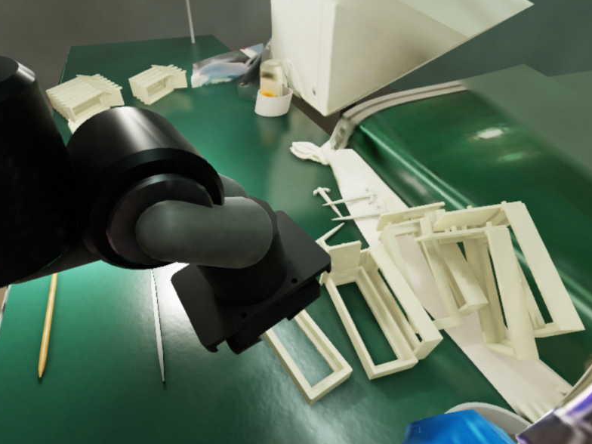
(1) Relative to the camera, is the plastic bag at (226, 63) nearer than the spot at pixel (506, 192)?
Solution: Nope.
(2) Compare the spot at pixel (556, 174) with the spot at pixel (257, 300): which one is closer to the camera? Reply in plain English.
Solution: The spot at pixel (257, 300) sits closer.
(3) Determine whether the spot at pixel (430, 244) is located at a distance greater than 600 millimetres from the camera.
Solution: Nope.
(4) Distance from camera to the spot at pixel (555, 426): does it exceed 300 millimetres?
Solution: Nope.
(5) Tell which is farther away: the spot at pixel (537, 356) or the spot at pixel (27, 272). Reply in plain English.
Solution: The spot at pixel (537, 356) sits farther back.
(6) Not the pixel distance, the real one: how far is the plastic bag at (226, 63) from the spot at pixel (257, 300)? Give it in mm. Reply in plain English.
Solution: It comes to 986 millimetres.
